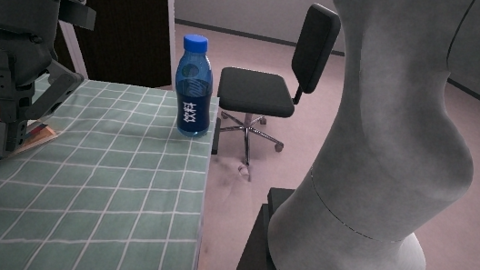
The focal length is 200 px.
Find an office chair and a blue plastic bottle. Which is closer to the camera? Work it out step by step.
Office chair: at (315, 28), depth ≈ 107.9 cm
Blue plastic bottle: at (187, 92), depth ≈ 37.5 cm
Compare the depths: 37.5 < 107.9
Closer to the camera: blue plastic bottle
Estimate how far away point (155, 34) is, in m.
1.256
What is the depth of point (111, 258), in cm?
25.5
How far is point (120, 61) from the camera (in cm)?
120.6
